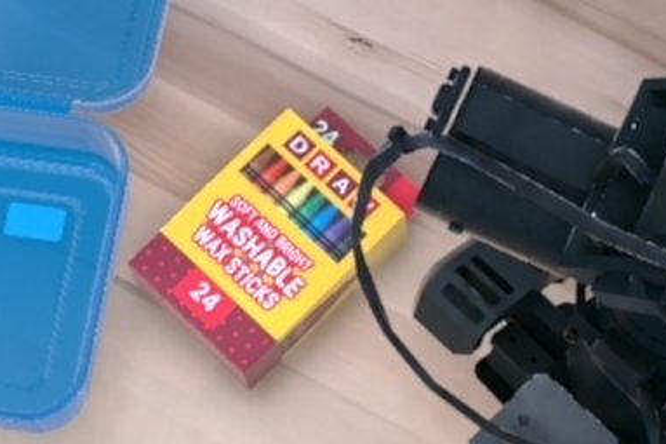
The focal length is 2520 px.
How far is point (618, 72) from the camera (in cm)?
111.4
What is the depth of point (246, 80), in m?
1.11
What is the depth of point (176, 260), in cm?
106.2
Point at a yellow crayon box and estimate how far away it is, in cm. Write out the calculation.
Position in the image: (293, 272)
Edges: (216, 176), (340, 302)
Size in pixels = √((340 - 216)² + (302 - 176)²) = 177 px
Actual size ≈ 7.5 cm
Depth = focal length × actual size / size in pixels = 2520 × 7.5 / 177 = 106.8 cm
